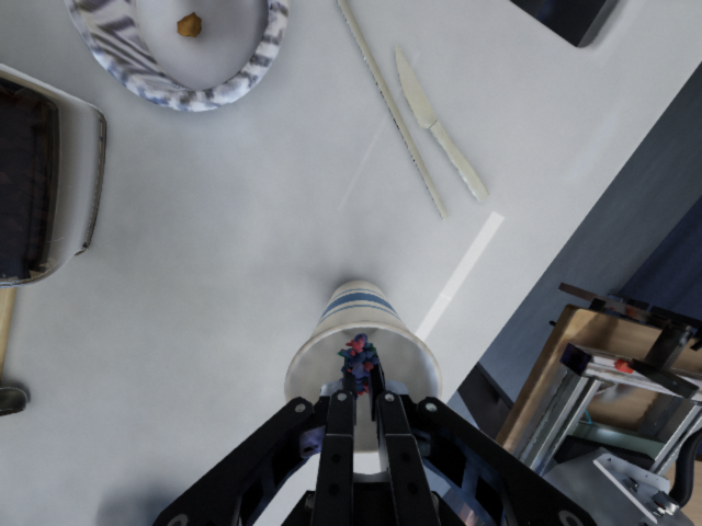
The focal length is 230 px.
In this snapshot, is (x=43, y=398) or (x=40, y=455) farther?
(x=40, y=455)

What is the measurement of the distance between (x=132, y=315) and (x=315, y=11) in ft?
1.080

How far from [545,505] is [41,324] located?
42.5 centimetres

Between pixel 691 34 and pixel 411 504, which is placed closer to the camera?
pixel 411 504

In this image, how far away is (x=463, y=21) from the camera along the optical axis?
7.06 inches

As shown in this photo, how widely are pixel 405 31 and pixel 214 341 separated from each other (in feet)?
1.109

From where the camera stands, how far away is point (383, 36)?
18.2 cm

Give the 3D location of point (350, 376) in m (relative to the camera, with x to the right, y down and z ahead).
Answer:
(0.000, 0.064, 0.127)

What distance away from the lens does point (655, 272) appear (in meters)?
1.133

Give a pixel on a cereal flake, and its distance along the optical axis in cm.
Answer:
(192, 21), 17.3 cm

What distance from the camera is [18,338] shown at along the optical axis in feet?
0.800

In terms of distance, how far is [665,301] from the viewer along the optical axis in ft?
3.842

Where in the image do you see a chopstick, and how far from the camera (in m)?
[342, 7], 0.174 m

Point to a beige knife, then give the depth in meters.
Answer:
(436,128), 0.194 meters

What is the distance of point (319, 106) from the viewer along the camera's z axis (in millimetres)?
193

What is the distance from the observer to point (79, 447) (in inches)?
11.00

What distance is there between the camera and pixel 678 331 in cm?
32.1

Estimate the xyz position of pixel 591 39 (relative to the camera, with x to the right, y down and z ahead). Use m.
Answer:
(0.197, -0.183, 0.185)

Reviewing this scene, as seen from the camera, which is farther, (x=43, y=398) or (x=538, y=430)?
(x=538, y=430)

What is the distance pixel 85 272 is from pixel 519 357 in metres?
1.651
